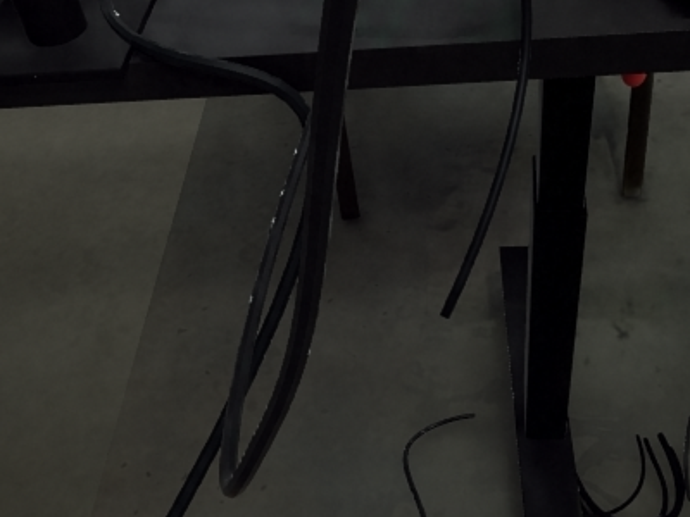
The spot at pixel (183, 123) sits 178 centimetres from the camera.
The photo places the spot at pixel (176, 402) at a depth of 131 centimetres.
The direct distance between the spot at pixel (294, 474) and the spot at pixel (414, 386) works out to 21 centimetres.
In camera coordinates, the spot at pixel (352, 105) has a depth of 175 centimetres.
The photo places the spot at pixel (414, 386) at a depth of 127 centimetres.
Of the spot at pixel (616, 202) and the spot at pixel (294, 474), the more remote from the camera is the spot at pixel (616, 202).
